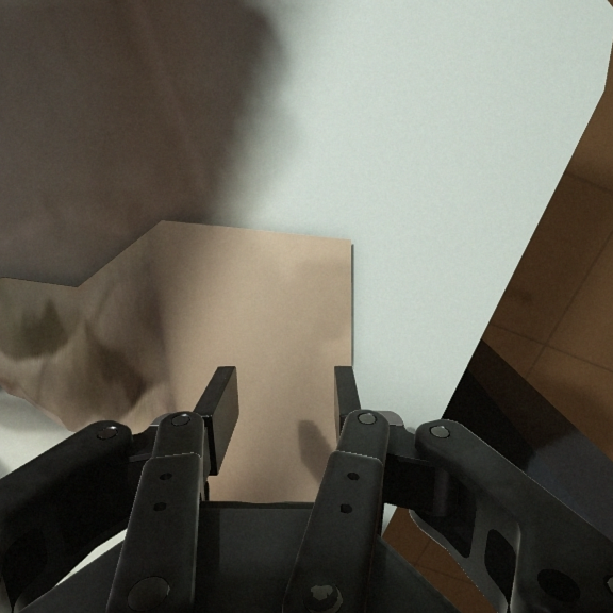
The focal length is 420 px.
The arm's lateral step to align the jaws with the point at 262,368 is 1.5 cm left.
The arm's lateral step to align the jaws with the point at 529,444 is 23.3 cm right.
On the wrist cam picture, the point at 529,444 is away from where the fingers aim, vertically, by 18.2 cm down.
